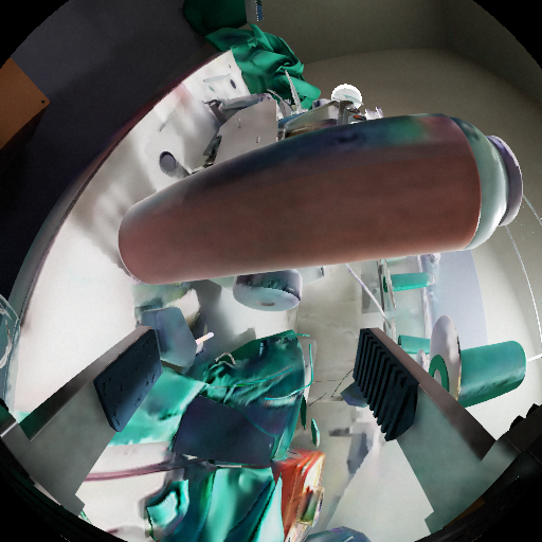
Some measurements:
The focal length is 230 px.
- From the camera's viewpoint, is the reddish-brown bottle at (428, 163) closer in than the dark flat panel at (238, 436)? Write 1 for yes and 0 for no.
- 1
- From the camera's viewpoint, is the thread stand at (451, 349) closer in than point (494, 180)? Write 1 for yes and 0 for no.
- 0
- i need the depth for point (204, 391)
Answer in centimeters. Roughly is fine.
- ~23 centimeters.
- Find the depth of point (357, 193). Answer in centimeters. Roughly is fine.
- ~9 centimeters.
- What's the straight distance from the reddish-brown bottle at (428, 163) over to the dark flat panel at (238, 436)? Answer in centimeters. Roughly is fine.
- ~32 centimeters.
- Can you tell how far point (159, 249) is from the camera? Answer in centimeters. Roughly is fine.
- ~15 centimeters.
